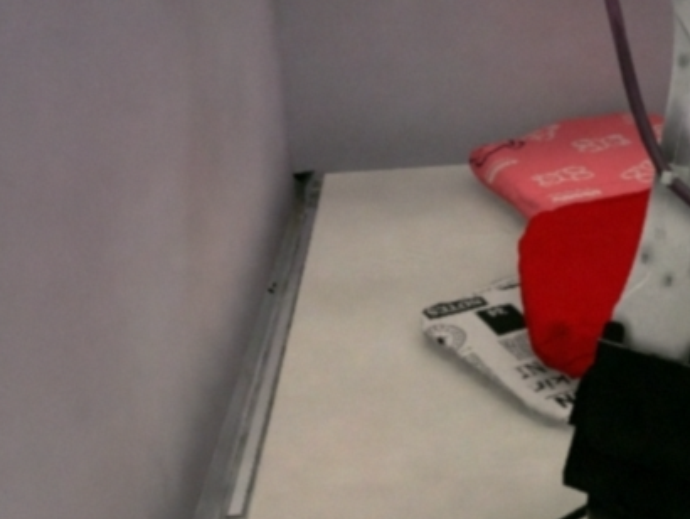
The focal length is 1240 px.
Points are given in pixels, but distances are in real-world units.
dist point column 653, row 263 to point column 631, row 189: 55.4 centimetres
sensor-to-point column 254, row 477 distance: 91.3 centimetres
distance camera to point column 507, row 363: 94.3 centimetres
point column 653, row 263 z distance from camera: 63.3 centimetres
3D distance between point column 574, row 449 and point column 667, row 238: 12.8 centimetres
